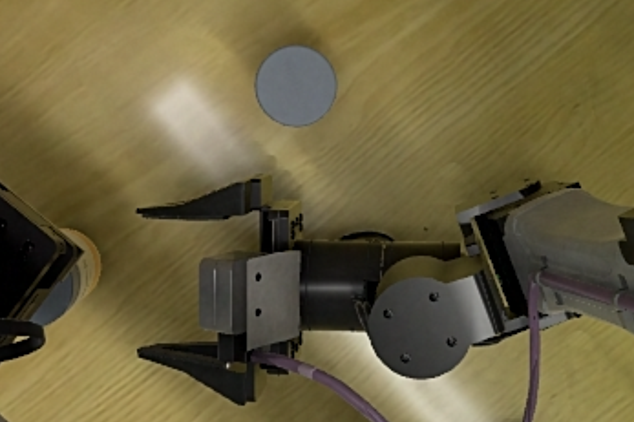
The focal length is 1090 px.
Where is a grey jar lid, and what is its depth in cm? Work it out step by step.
Pixel: (304, 79)
Endpoints: (267, 56), (325, 115)
Span in pixels = √((325 − 267)² + (115 − 56)²) = 83 px
True span ≈ 5.0 cm
Depth = focal length × true span ÷ span in pixels = 1090 × 5.0 ÷ 83 = 65.7 cm
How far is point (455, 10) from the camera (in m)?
0.763
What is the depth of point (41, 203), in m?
0.754
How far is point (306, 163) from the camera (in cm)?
76.3
